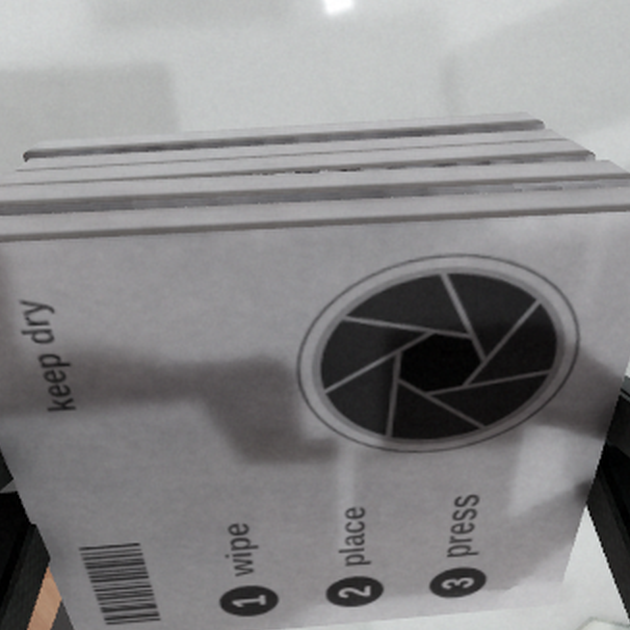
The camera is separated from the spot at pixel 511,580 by 113 mm.
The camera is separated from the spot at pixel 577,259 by 69 mm.
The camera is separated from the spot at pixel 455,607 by 117 mm.
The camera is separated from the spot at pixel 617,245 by 68 mm.
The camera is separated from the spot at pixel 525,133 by 89 mm.
